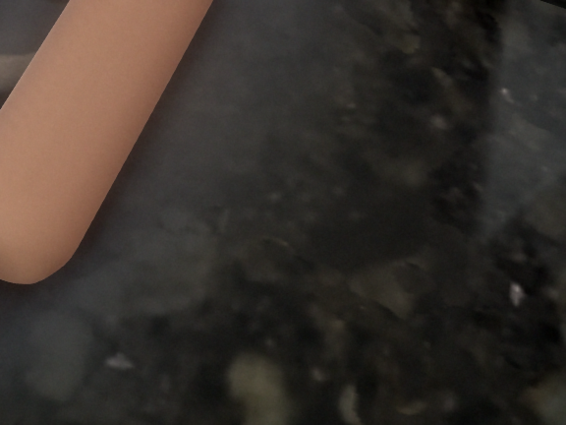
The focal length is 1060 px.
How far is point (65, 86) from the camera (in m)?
0.319
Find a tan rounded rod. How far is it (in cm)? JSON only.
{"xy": [39, 137], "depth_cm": 31.1}
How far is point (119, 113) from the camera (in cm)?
32.5
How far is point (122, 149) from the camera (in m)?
0.328
